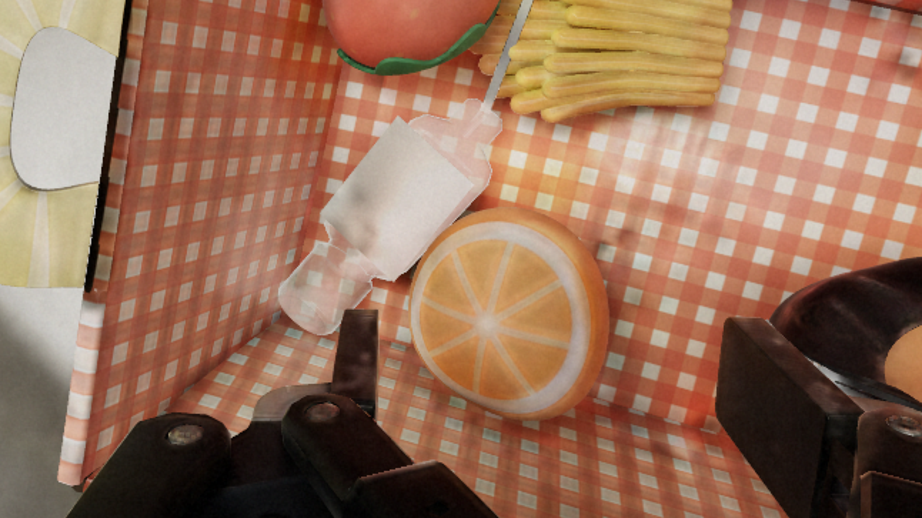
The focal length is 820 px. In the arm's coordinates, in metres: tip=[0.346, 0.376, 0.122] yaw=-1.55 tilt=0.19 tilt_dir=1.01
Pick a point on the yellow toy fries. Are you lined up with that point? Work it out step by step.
Yellow toy fries: at (570, 47)
Where the gripper would land: (537, 288)
Gap right in the image ≈ 0.007 m
Gap up in the image ≈ 0.062 m
Image right, in the arm's axes = (cos(yaw), sin(yaw)) = (cos(-1.55), sin(-1.55)) = (0.021, -1.000)
Image up, in the arm's axes = (-sin(yaw), cos(yaw)) = (1.000, 0.021)
Move = gap right * image right + gap up * image up = 0.007 * (0.021, -1.000) + 0.062 * (1.000, 0.021) = (0.062, -0.006) m
New position = tip + move = (0.346, 0.376) + (0.062, -0.006) = (0.408, 0.370) m
Distance to move = sqrt(0.062^2 + (-0.006)^2) = 0.062 m
Lined up (within 0.02 m)? 0.062 >= 0.02, so no
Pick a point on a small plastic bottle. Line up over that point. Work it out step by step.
Small plastic bottle: at (440, 170)
Where the gripper would land: (537, 288)
Gap right in the image ≈ -0.027 m
Gap up in the image ≈ 0.027 m
Image right, in the arm's axes = (cos(yaw), sin(yaw)) = (cos(-1.55), sin(-1.55)) = (0.021, -1.000)
Image up, in the arm's axes = (-sin(yaw), cos(yaw)) = (1.000, 0.021)
Move = gap right * image right + gap up * image up = -0.027 * (0.021, -1.000) + 0.027 * (1.000, 0.021) = (0.026, 0.028) m
New position = tip + move = (0.346, 0.376) + (0.026, 0.028) = (0.372, 0.404) m
Distance to move = sqrt(0.026^2 + 0.028^2) = 0.038 m
Lined up before moving (within 0.02 m)? 0.038 >= 0.02, so no
